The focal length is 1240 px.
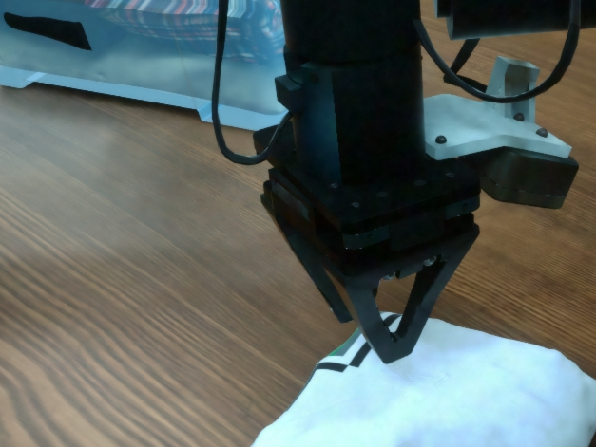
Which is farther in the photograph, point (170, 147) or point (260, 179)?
point (170, 147)

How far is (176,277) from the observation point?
832mm

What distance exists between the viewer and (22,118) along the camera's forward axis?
1086mm

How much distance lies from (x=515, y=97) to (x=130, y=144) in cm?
57.3

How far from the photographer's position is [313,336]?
75.4 cm

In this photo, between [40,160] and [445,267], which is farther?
[40,160]

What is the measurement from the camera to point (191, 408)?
710mm

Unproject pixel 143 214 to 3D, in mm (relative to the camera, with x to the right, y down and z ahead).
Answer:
(-114, -7, 912)

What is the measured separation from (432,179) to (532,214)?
1.103 feet

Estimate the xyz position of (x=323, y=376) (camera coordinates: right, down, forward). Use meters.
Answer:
(0.014, 0.082, 0.661)

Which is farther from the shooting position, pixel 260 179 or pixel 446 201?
pixel 260 179

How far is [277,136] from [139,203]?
0.416 meters

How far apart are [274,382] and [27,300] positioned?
20.5cm

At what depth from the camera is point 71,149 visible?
3.347 ft

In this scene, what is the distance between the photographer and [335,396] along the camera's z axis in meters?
0.644

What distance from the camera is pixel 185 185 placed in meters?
0.941

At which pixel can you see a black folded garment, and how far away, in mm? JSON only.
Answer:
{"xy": [40, 25], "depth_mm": 1075}

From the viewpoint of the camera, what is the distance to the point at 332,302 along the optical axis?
60.3cm
